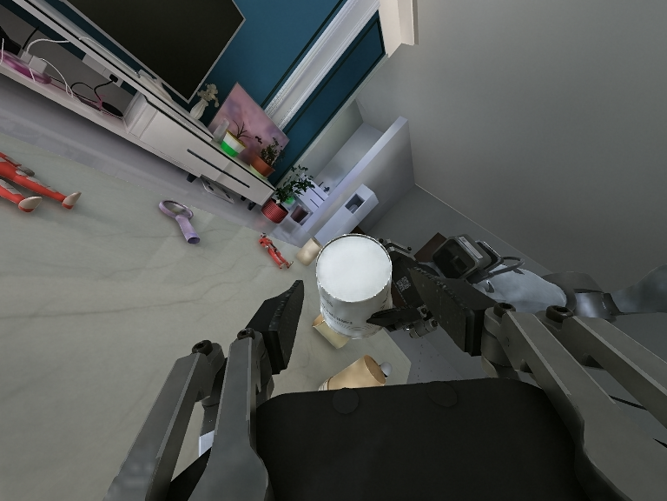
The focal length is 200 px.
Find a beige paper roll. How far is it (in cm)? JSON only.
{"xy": [312, 246], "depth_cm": 80.1}
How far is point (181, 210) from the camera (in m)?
0.448
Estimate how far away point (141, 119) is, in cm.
130.2
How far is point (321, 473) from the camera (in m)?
0.031
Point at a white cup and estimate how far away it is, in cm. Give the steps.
Pixel: (366, 282)
Edges: (317, 287), (390, 285)
Size in the image = √((390 − 317)² + (287 − 285)²) = 73 px
Physical size ≈ 4.9 cm
Distance = focal length × physical size ÷ size in the image = 200 × 4.9 ÷ 73 = 13.4 cm
